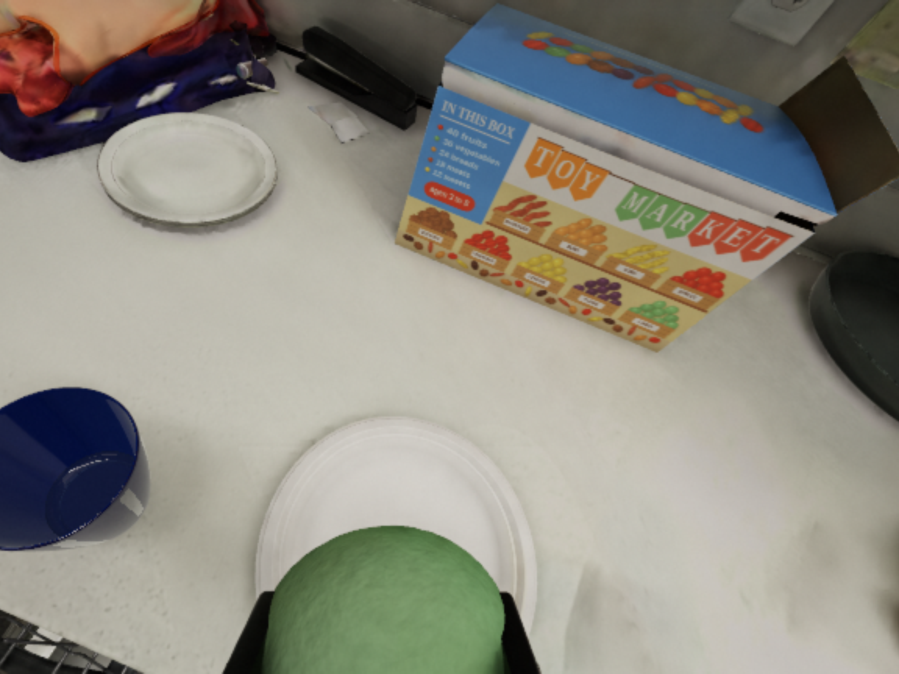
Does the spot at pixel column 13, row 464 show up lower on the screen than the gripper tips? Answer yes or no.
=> No
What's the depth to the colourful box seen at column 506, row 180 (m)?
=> 0.348 metres
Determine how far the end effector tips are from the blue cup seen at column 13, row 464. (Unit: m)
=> 0.233 metres
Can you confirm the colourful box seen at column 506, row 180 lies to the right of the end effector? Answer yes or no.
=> Yes
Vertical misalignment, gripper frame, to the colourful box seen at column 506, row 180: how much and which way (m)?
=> Up 0.174 metres
